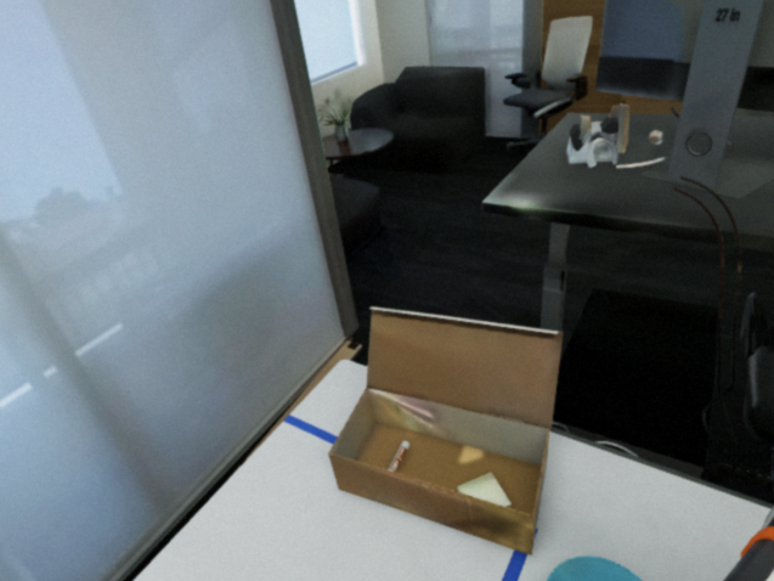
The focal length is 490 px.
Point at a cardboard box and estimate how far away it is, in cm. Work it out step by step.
Pixel: (438, 393)
Edges: (427, 518), (461, 317)
Apparent span = √((461 − 427)² + (518 − 317)²) = 204 px
True span ≈ 40.0 cm
Depth = focal length × true span / apparent span = 490 × 40.0 / 204 = 96.1 cm
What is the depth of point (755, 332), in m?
1.329
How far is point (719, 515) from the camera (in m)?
0.896
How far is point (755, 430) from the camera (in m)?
1.275
